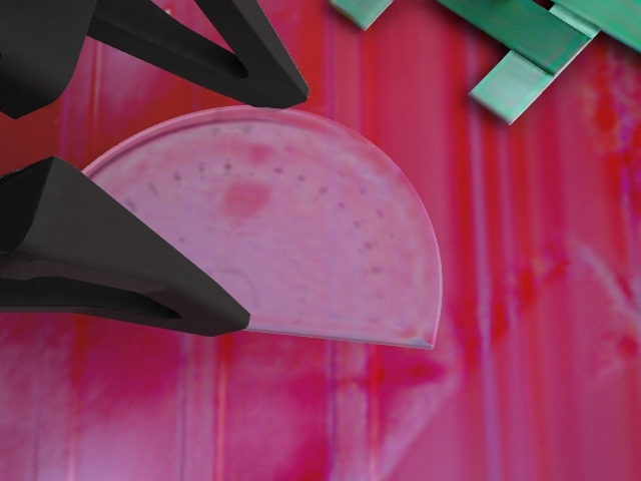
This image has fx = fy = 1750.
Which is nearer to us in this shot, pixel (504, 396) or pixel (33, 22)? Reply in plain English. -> From the camera's viewpoint, the closer of pixel (504, 396) and pixel (33, 22) is pixel (33, 22).
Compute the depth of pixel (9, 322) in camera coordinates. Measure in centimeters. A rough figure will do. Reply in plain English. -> The depth of pixel (9, 322) is 47 cm.
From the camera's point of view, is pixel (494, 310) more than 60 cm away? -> No.
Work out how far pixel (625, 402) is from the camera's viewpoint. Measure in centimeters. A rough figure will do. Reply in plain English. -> Judging by eye, pixel (625, 402) is 42 cm from the camera.
